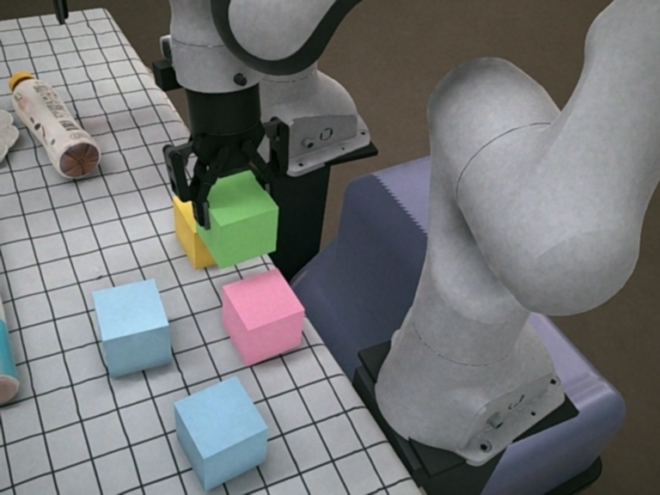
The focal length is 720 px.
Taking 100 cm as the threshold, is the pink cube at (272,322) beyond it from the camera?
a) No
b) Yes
a
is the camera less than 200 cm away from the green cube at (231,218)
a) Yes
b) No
a
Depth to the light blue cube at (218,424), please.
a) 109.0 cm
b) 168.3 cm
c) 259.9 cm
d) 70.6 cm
d
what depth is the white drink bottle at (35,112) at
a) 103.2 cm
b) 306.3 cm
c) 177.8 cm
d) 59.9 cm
a
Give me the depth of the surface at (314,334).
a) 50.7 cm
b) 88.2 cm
b
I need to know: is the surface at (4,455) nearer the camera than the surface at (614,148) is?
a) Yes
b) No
b
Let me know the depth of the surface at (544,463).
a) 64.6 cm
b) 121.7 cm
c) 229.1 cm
b
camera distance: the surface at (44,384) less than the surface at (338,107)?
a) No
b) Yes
b
